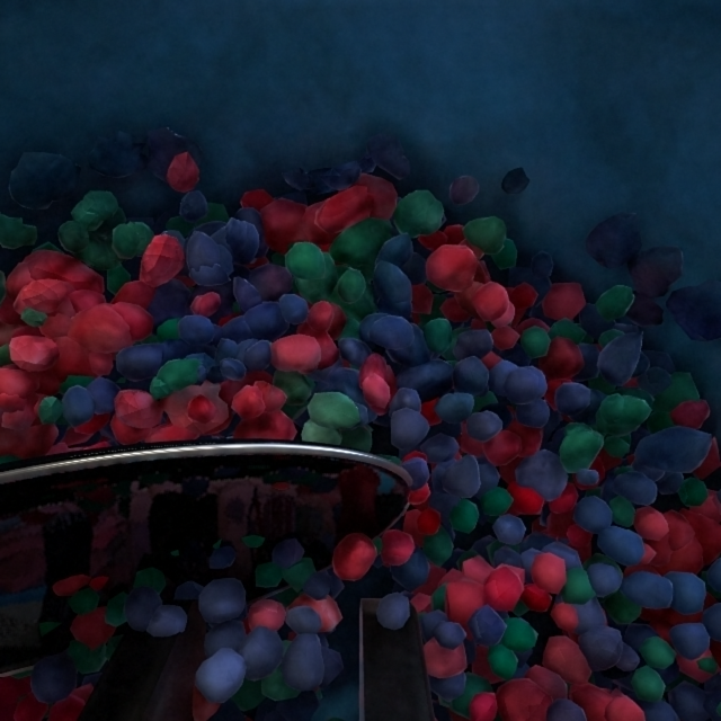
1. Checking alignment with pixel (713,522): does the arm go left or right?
right
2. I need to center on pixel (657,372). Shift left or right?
right
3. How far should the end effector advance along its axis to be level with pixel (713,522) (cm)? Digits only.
1.0
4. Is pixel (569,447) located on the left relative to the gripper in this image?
Nope.
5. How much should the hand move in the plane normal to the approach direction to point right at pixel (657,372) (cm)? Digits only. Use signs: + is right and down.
5.2, -3.5
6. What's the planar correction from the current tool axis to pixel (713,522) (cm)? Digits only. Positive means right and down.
6.0, -1.4
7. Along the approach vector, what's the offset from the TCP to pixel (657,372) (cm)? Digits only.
1.5
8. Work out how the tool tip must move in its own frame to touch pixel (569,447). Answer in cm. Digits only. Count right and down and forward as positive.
3.8, -2.7, 0.7
